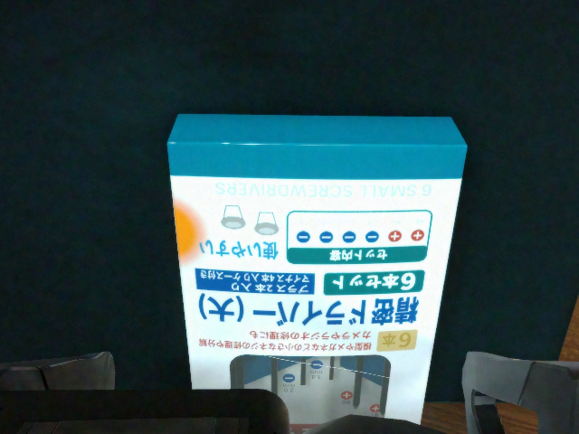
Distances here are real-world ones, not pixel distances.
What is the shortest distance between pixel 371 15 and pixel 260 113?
3.9cm

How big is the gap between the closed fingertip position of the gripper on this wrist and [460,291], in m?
0.064

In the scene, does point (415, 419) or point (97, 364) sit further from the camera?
point (415, 419)

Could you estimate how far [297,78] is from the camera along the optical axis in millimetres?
171

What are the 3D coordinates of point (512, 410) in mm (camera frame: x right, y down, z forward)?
(124, 108, 354)

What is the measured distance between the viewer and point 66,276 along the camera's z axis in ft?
0.674

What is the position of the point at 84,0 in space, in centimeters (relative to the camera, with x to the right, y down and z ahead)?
(-5.2, -5.5, 16.0)

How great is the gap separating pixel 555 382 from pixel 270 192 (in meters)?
0.082

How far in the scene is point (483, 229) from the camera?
19.6cm

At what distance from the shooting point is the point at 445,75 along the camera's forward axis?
0.559 feet

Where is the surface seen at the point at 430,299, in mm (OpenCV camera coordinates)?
(41, 24, 186)

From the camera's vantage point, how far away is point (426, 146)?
161 millimetres

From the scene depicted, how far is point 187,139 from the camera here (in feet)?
0.531

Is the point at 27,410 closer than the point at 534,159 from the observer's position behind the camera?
Yes

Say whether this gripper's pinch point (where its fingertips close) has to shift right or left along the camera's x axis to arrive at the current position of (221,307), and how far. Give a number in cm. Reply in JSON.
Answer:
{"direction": "left", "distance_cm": 2.0}

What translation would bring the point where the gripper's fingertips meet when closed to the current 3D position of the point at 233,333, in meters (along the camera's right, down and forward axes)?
(-0.016, -0.012, 0.003)

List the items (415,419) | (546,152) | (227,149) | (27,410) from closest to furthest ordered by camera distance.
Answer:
(27,410) < (227,149) < (546,152) < (415,419)

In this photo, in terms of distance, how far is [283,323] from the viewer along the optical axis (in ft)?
0.617

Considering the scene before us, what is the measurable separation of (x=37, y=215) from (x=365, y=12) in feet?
0.372

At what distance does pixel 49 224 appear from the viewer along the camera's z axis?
19.5 cm

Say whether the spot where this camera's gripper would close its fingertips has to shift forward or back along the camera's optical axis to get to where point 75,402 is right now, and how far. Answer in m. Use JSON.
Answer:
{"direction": "back", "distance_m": 0.084}

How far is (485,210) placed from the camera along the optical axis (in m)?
0.192

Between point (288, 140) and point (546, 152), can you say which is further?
point (546, 152)

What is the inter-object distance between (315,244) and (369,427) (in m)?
0.126

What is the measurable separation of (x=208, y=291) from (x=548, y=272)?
0.109 meters

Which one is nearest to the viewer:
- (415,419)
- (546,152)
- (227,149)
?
(227,149)

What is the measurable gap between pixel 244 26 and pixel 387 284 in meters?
0.081
